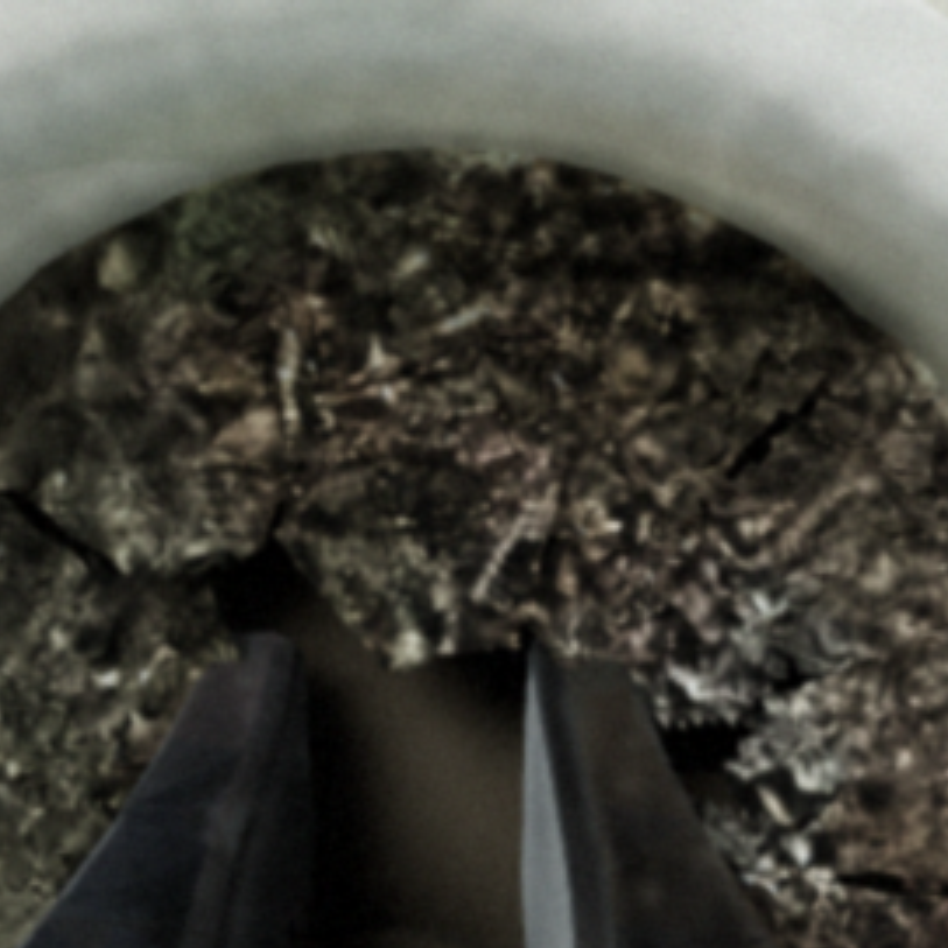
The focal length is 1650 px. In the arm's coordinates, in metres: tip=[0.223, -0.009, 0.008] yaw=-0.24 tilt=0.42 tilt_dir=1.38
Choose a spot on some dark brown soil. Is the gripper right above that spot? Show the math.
Dark brown soil: at (173, 253)
Spot straight below the gripper: (421, 705)
Error right in the image ≈ -0.018 m
Error up in the image ≈ 0.038 m
Image right, in the arm's axes = (cos(yaw), sin(yaw)) = (cos(-0.24), sin(-0.24)) = (0.971, -0.238)
Image up, in the arm's axes = (-sin(yaw), cos(yaw)) = (0.238, 0.971)
Move = error right × image right + error up × image up = -0.018 × (0.971, -0.238) + 0.038 × (0.238, 0.971) = (-0.008, 0.041) m
Goal = tip + move = (0.223, -0.009) + (-0.008, 0.041) = (0.215, 0.032) m
Distance to move = √((-0.008)² + 0.041²) = 0.042 m
Lined up (within 0.02 m)? 0.042 ≥ 0.02, so no
